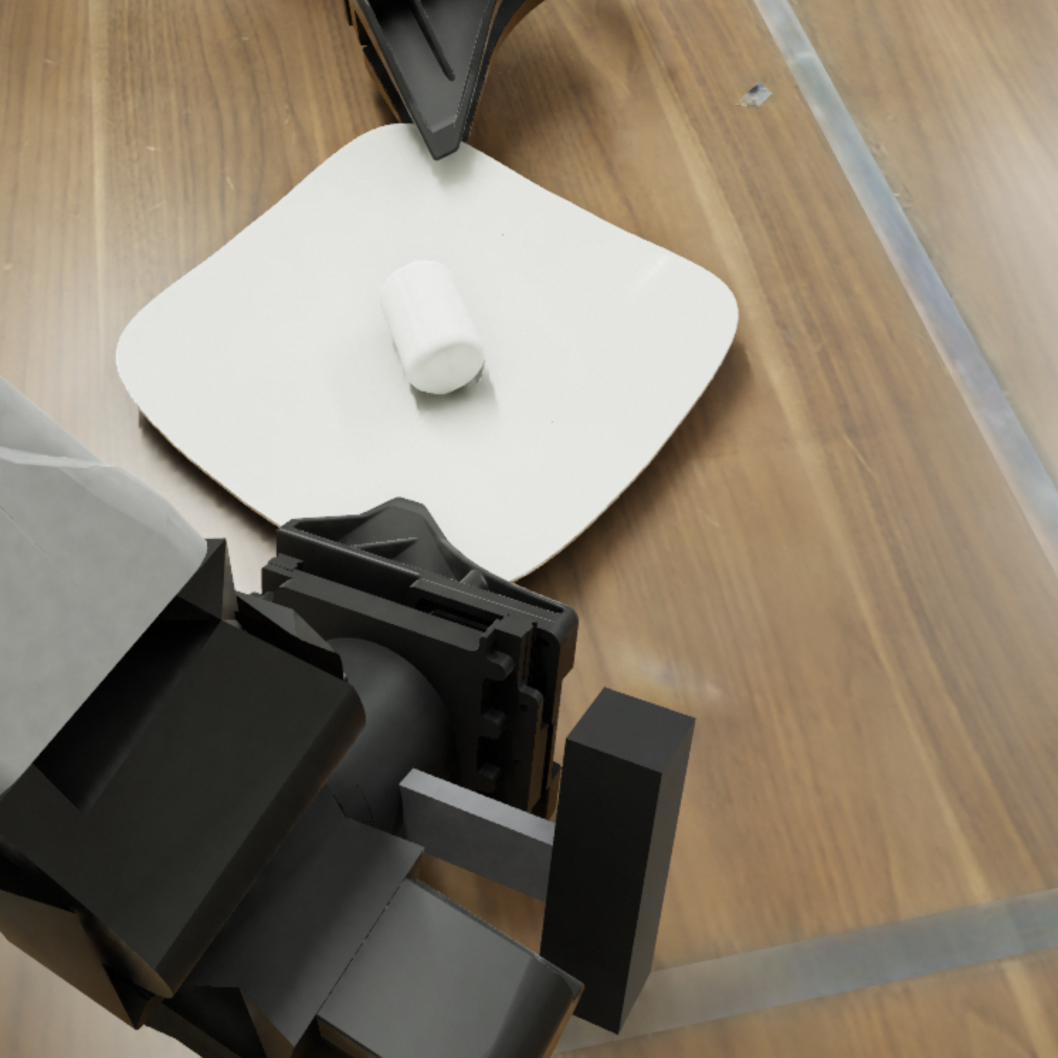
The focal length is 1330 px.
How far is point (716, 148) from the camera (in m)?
0.651
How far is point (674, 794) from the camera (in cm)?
33.7
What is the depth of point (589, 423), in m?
0.541
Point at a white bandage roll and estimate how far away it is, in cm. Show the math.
Pixel: (419, 319)
Endpoints: (408, 263), (455, 388)
Span in pixels = √((455 - 408)² + (388 - 263)²) = 134 px
Actual span ≈ 5.5 cm
Depth = focal length · actual span / span in pixels = 1330 · 5.5 / 134 = 54.6 cm
